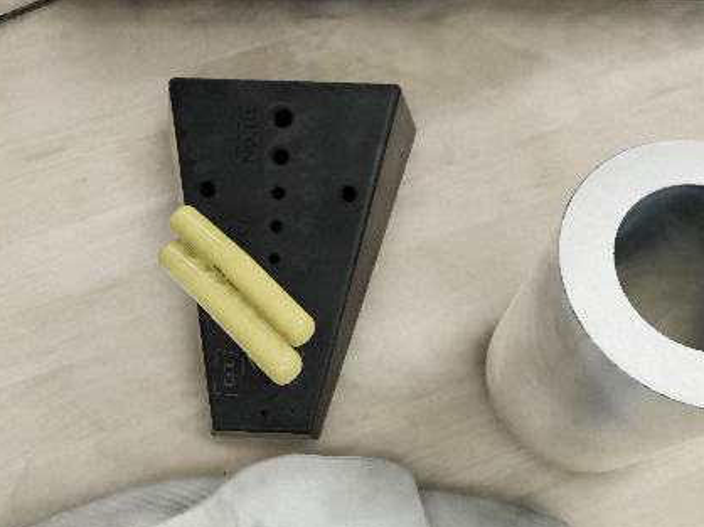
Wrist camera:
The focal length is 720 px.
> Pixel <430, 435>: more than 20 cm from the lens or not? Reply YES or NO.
YES
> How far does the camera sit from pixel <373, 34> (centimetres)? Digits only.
47.7
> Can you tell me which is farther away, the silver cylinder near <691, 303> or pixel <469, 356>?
pixel <469, 356>
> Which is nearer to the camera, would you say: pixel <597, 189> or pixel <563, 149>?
pixel <597, 189>
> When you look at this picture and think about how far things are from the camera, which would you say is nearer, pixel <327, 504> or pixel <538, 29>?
pixel <327, 504>
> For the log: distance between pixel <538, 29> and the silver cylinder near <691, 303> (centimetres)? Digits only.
23.8
